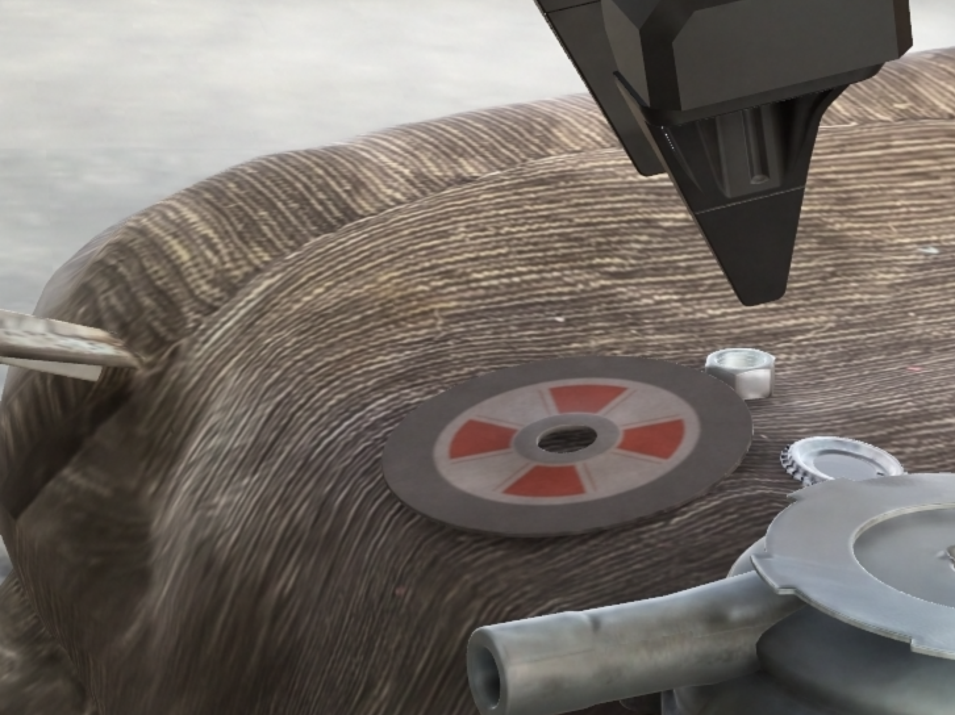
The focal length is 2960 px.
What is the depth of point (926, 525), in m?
0.66
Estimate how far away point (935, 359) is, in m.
0.87
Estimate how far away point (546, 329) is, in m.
0.86
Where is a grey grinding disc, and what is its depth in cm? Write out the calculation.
Location: (666, 464)
Edges: (381, 469), (752, 423)
Span in the image = √((752 - 381)² + (469 - 423)²) = 374 px
True span ≈ 9.8 cm
Distance from the camera = focal length · true span / span in the image = 2960 · 9.8 / 374 = 77.6 cm
